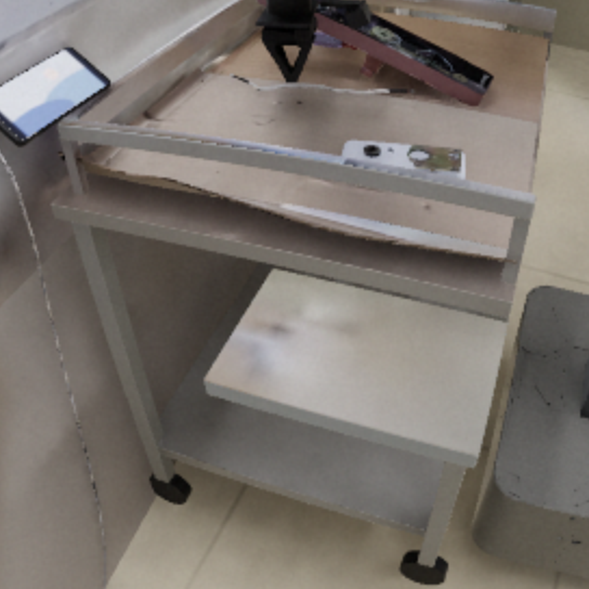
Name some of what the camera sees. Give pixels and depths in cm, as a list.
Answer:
- long reddish-pink housing [412,53]: 90.6 cm
- thin black screen [48,94]: 68.9 cm

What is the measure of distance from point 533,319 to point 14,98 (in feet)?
3.086

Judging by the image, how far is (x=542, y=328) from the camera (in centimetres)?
115.2

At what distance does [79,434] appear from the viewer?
0.930 meters

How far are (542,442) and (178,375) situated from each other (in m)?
0.644

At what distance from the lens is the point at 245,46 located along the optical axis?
1.074 meters

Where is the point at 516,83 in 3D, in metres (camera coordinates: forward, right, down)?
(0.953, 0.342, -0.328)

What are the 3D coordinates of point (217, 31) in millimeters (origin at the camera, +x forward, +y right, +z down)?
(956, -117, -402)

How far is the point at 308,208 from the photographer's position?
70.2cm

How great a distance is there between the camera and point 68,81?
713 mm

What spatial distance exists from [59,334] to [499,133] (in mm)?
647

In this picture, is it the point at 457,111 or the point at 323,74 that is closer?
the point at 457,111

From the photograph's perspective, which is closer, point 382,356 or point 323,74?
point 382,356

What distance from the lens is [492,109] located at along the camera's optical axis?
0.883 meters

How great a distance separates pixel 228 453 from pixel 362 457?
214mm

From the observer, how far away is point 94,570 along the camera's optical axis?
1006mm

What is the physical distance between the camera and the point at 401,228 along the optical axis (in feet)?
2.205

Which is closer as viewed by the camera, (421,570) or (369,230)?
(369,230)
